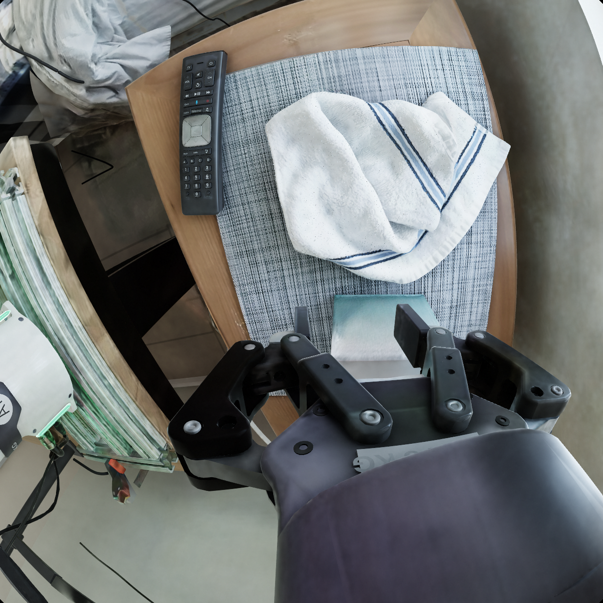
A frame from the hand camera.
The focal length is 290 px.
(1) How far is the spot at pixel 335,7 to the black remote near 205,119 in m?
Solution: Roughly 0.194m.
(2) How far is the white towel near 362,191 to the spot at pixel 167,577 in m?
Solution: Roughly 0.944m.
(3) How far is the spot at pixel 466,568 to the spot at pixel 591,379 in m?
Solution: Roughly 0.424m.
(4) How far is the spot at pixel 490,105 to the spot at pixel 386,348 in m?
Solution: Roughly 0.293m.
(5) quick check: the black remote near 205,119 or the spot at pixel 309,359 closer to cam?
Solution: The spot at pixel 309,359.
(6) At what distance from the camera does the spot at pixel 167,577 appear in m?
Solution: Roughly 0.462m.
(7) Is the white towel near 362,191 less than 0.1m away from where the picture was taken? Write 1 for yes and 0 for no.
Solution: 0
